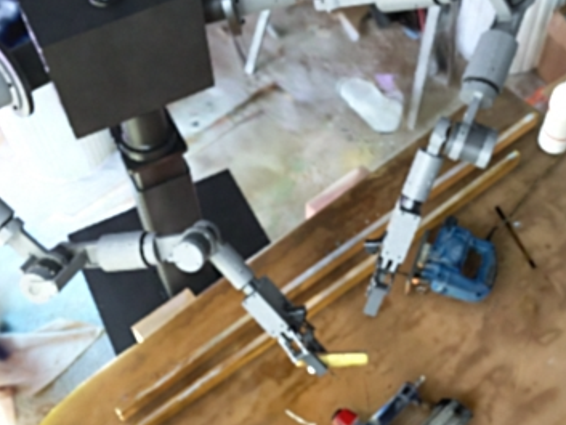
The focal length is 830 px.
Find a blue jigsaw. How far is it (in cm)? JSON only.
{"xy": [454, 238], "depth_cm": 194.2}
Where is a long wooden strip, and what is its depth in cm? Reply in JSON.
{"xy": [146, 398], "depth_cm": 182.4}
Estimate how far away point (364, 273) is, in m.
1.955
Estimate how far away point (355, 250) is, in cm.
199.9
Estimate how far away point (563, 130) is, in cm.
204.4
